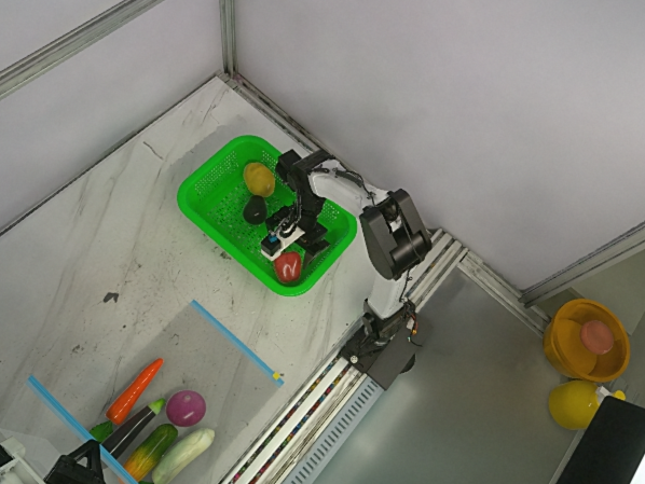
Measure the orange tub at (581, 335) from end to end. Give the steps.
True size ≈ 19.0 cm
Edges: (550, 323), (628, 362)
Size in pixels = sqrt((628 - 550)^2 + (362 - 323)^2) = 87 px
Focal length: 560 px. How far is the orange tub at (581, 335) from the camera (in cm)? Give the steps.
Distance = focal length * true size / size in pixels = 560 * 19.0 / 87 = 122.3 cm
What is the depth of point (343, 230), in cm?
130.9
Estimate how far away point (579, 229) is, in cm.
109.5
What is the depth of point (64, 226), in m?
1.26
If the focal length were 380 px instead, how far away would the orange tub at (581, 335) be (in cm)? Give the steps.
Distance = focal length * true size / size in pixels = 380 * 19.0 / 87 = 83.0 cm
